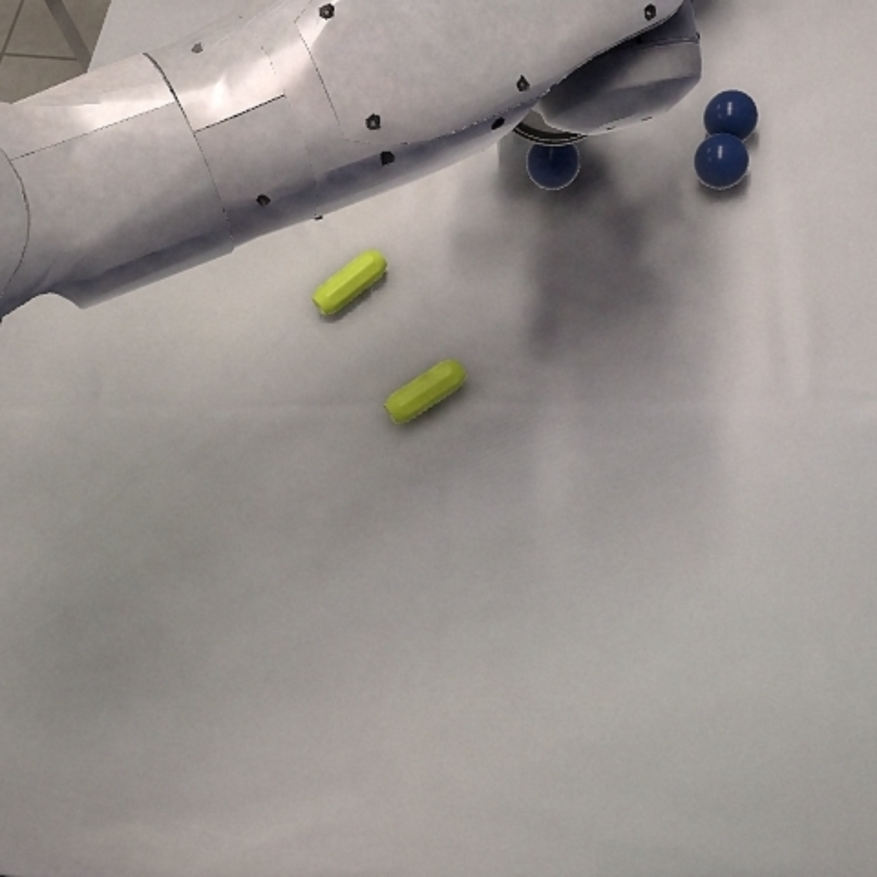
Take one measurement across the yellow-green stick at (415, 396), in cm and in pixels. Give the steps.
Physical size ≈ 5.3 cm
Edge pixels: (389, 414), (462, 367)
Size in the image = √((462 − 389)² + (414 − 367)²) = 87 px
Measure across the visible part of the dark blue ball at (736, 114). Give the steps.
Physical size ≈ 3.4 cm
Edge pixels: (705, 108), (757, 119)
Size in the image = √((757 − 705)² + (119 − 108)²) = 53 px
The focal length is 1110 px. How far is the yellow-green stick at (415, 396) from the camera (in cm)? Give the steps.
Depth = focal length × physical size ÷ size in the image = 1110 × 5.3 ÷ 87 = 67.6 cm
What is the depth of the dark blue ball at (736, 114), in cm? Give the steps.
Depth = focal length × physical size ÷ size in the image = 1110 × 3.4 ÷ 53 = 71.2 cm
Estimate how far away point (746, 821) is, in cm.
57.6
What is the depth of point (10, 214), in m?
0.376
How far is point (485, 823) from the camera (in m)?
0.584
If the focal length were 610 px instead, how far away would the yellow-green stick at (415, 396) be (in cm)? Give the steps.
Depth = focal length × physical size ÷ size in the image = 610 × 5.3 ÷ 87 = 37.2 cm
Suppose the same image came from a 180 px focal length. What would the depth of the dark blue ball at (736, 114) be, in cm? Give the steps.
Depth = focal length × physical size ÷ size in the image = 180 × 3.4 ÷ 53 = 11.5 cm
